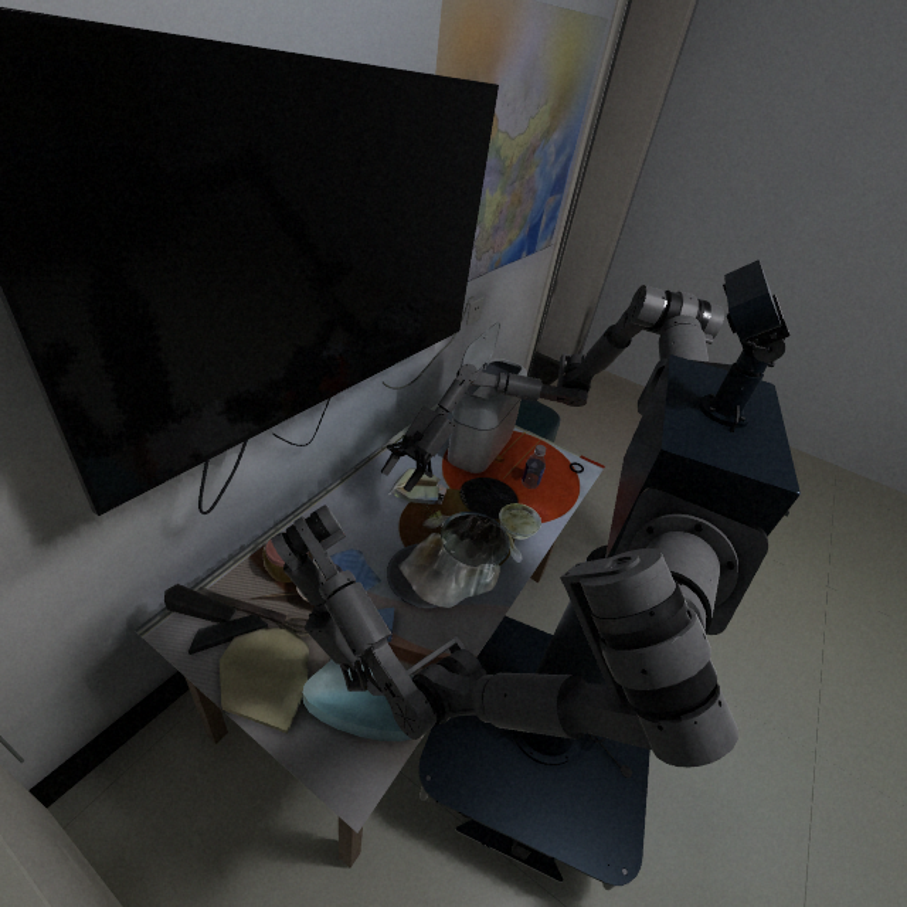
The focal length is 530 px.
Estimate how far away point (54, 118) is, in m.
0.58
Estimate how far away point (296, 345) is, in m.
1.06
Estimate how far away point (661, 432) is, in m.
0.68
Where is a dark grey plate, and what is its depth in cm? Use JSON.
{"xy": [400, 586], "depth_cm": 125.4}
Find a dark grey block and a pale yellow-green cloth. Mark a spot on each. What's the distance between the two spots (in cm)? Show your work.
Dark grey block: at (221, 612), depth ≈ 112.0 cm
Pale yellow-green cloth: at (252, 685), depth ≈ 102.2 cm
Offset in the image plane ≈ 15.1 cm
Depth offset = 112.0 - 102.2 = 9.8 cm
Total distance = sqrt(offset in the image plane^2 + depth offset^2) = sqrt(15.1^2 + 9.8^2) = 18.0 cm
